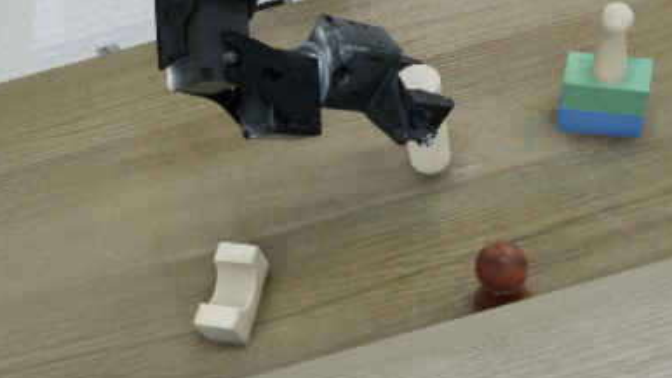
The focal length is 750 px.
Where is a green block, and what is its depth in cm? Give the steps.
Position in the image: (580, 89)
Opposite edges: (562, 78), (649, 88)
Span in pixels = √((649 − 562)² + (88 − 78)²) = 88 px
Physical span ≈ 5.8 cm
Depth = focal length × physical span / span in pixels = 750 × 5.8 / 88 = 49.4 cm
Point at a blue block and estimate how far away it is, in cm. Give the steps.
Position in the image: (631, 126)
Opposite edges: (557, 113), (640, 132)
Span in pixels = √((640 − 557)² + (132 − 113)²) = 85 px
Physical span ≈ 6.1 cm
Depth = focal length × physical span / span in pixels = 750 × 6.1 / 85 = 53.8 cm
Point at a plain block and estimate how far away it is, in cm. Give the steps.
Position in the image: (237, 319)
Opposite edges: (217, 341), (245, 243)
Span in pixels = √((245 − 217)² + (341 − 243)²) = 102 px
Physical span ≈ 6.7 cm
Depth = focal length × physical span / span in pixels = 750 × 6.7 / 102 = 49.3 cm
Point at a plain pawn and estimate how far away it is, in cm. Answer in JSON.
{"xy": [610, 54], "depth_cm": 49.6}
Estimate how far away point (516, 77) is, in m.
0.60
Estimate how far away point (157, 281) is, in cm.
55.0
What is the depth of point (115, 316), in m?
0.54
